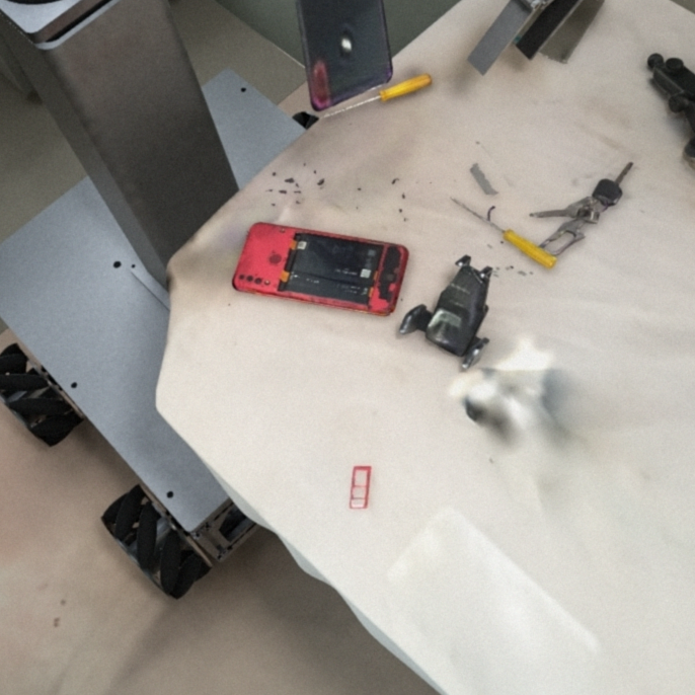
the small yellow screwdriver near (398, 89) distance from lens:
1003 millimeters
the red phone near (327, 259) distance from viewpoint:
923 millimeters
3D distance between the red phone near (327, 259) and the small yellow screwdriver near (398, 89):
220 millimeters
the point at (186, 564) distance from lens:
1407 millimeters
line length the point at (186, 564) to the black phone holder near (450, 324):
734 millimeters
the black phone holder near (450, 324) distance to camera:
855 millimeters
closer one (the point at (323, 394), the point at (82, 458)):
the point at (323, 394)
